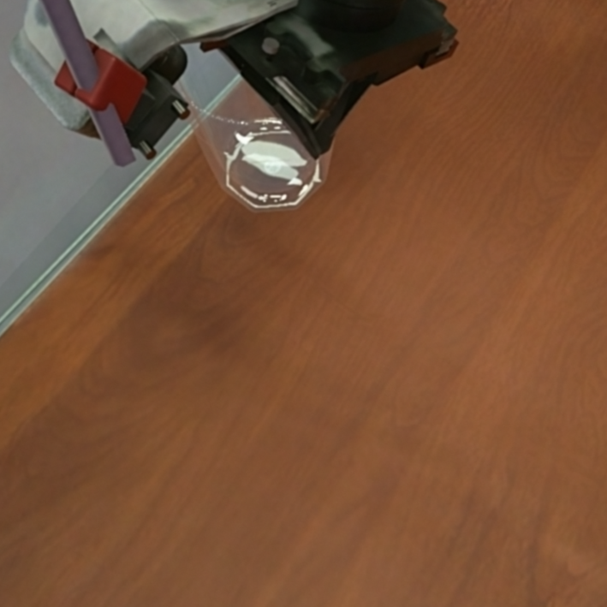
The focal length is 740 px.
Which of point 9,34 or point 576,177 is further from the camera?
point 576,177

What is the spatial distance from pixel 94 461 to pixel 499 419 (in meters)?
0.201

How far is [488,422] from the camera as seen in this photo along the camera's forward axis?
0.376 m

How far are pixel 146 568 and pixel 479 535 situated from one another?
0.154 m

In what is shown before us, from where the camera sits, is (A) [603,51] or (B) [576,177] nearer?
(B) [576,177]

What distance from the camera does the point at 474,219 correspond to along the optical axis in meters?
0.429

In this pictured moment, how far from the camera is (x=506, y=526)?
13.91 inches

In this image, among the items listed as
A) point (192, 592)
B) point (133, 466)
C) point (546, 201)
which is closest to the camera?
point (192, 592)

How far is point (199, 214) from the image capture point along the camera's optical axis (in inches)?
17.01

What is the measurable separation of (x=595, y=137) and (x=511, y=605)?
28.2cm

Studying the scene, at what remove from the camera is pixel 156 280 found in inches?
16.27

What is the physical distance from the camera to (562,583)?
34.2 centimetres

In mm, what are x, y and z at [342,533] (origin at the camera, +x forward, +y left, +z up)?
(353, -18, -108)

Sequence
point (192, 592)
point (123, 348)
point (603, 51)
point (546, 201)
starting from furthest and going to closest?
point (603, 51), point (546, 201), point (123, 348), point (192, 592)

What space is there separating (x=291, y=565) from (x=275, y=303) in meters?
0.134

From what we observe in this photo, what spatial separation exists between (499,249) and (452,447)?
0.393 feet

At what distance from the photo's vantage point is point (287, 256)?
0.419 m

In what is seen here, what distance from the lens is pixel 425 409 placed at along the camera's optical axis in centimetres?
37.9

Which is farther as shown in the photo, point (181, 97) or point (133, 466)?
point (133, 466)

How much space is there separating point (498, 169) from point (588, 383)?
14.1 cm

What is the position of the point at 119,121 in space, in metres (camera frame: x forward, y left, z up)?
(0.204, 0.050, 0.049)

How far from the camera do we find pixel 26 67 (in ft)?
0.768

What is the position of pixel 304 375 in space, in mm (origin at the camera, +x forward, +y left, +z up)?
(388, -1, -37)
